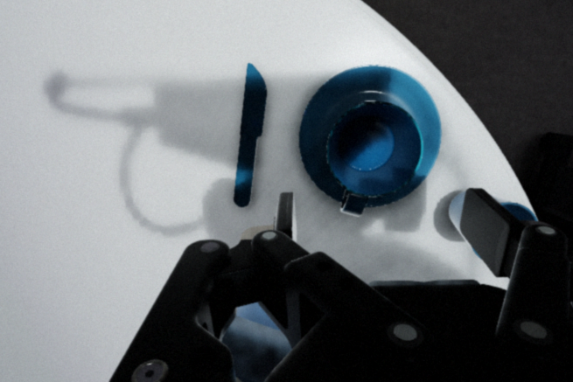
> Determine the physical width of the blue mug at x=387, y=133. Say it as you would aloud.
Two inches
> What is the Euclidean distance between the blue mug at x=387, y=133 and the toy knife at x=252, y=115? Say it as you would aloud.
Four inches
